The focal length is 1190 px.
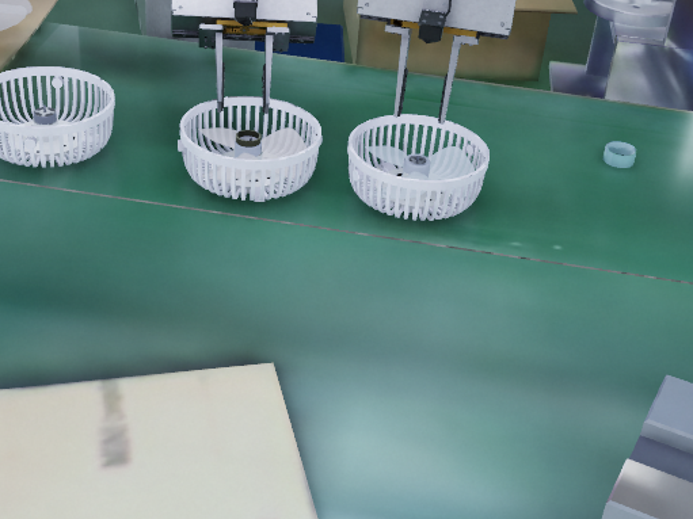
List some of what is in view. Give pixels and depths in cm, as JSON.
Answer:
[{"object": "white fan housing", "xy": [372, 182], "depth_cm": 129.8}, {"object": "white fan blade", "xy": [3, 11], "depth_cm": 163.9}]

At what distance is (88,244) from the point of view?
48.54 inches

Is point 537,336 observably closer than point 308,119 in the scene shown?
Yes

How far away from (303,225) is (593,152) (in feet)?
1.372

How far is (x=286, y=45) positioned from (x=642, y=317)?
0.509 m

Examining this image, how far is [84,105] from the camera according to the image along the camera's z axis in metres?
1.489

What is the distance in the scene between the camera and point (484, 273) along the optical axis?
4.098 ft

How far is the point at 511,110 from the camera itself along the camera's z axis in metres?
1.576

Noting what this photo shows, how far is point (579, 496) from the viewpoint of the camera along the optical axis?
38.53 inches

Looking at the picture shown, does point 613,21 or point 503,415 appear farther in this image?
point 613,21

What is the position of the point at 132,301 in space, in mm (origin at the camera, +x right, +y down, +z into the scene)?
(-209, 41, 1156)

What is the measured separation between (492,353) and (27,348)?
0.434 metres

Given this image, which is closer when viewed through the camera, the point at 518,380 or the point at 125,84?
the point at 518,380

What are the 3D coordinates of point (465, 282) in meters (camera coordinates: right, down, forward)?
(0.124, 0.024, 1.231)

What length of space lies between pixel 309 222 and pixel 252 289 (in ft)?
0.462

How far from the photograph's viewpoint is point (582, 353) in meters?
1.146

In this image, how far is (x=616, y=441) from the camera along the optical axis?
1.041 m

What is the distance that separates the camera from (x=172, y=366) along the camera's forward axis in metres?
1.077
